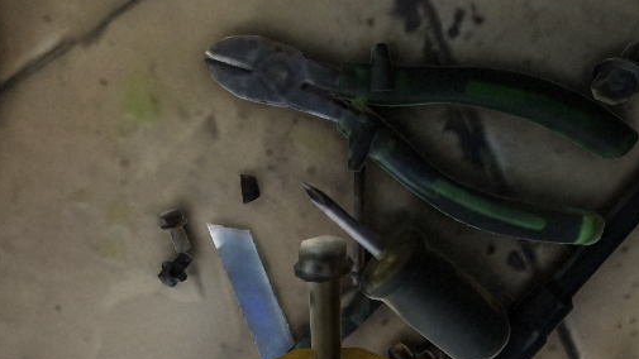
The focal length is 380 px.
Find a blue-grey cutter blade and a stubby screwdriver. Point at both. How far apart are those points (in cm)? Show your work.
Blue-grey cutter blade: at (238, 243), depth ≈ 16.4 cm
Stubby screwdriver: at (472, 324), depth ≈ 14.1 cm
Gap in the image plane ≈ 9.6 cm
Depth gap = 16.4 − 14.1 = 2.3 cm
Total distance = √(gap in the image plane² + depth gap²) = √(9.6² + 2.3²) = 9.9 cm
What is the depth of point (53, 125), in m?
0.158
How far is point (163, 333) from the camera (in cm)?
18.1
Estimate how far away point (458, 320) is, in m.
0.140
